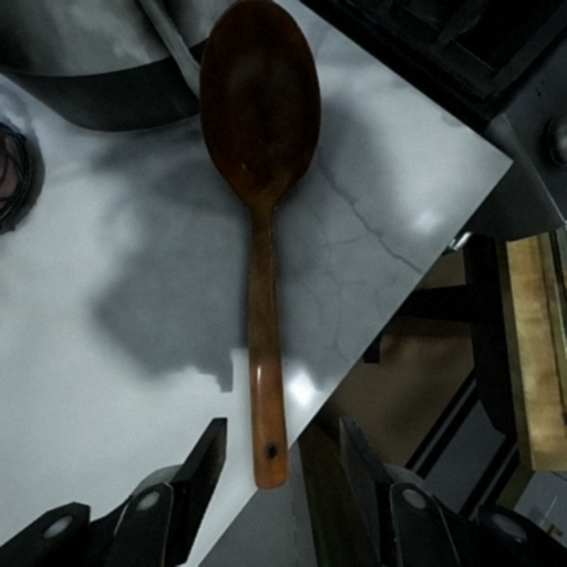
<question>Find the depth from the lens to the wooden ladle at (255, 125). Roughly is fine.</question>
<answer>Around 5 inches</answer>
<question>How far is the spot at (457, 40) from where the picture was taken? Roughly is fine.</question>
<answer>Around 8 inches</answer>
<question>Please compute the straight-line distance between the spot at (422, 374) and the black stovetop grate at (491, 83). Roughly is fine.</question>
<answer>Around 50 inches</answer>
